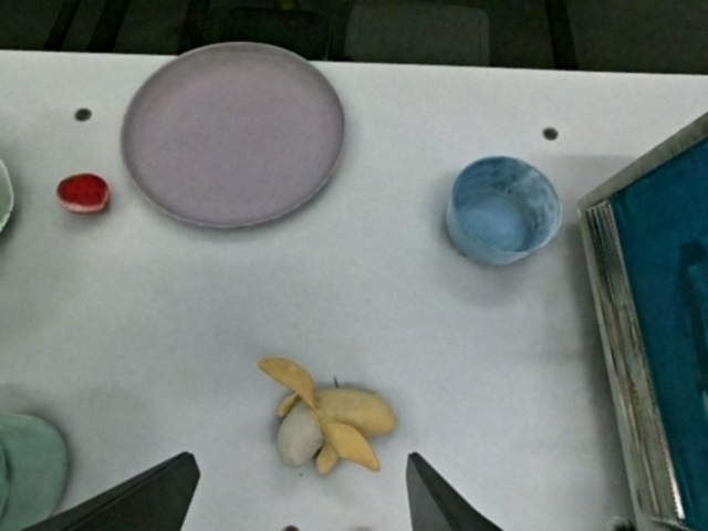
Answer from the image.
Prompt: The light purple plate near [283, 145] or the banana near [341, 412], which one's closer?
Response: The nearer to the camera, of the banana near [341, 412] and the light purple plate near [283, 145], is the banana.

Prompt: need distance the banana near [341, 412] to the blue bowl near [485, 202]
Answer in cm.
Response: The blue bowl near [485, 202] lies at a distance from the banana near [341, 412] of about 28.7 cm.

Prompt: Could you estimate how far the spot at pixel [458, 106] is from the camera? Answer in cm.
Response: From the viewpoint of this photo, the spot at pixel [458, 106] is 47.8 cm away.

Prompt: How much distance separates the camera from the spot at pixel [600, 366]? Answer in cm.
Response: The picture puts the spot at pixel [600, 366] at a depth of 37.5 cm.

